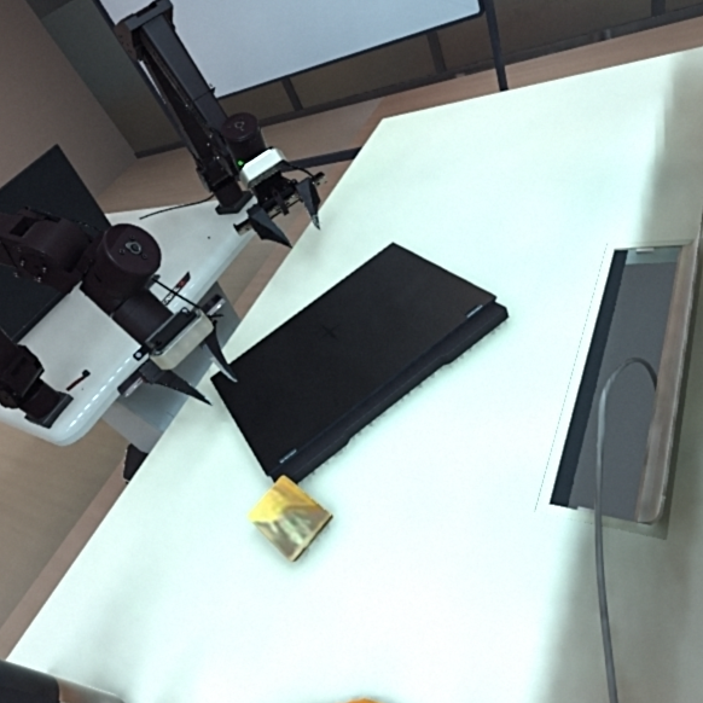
**Question:** Please tell me the depth of the surface at <558, 651> as seen from the camera. (Unit: centimetres) Digits only.
**Answer:** 39.5

**Question:** Which lies at a shorter distance from the camera: the dark laptop at <398, 294> or the yellow block at <286, 522>?
**Answer:** yellow block

**Question:** The surface at <240, 17> closer than 400cm to the lens?
**Answer:** Yes

**Question:** Could you check which is nearer to the camera, the surface at <179, 216> or the surface at <600, 133>?
**Answer:** surface at <600, 133>

**Question:** Of the two, the surface at <282, 652> and the surface at <551, 141>, which one is farther back?
**Answer:** surface at <551, 141>

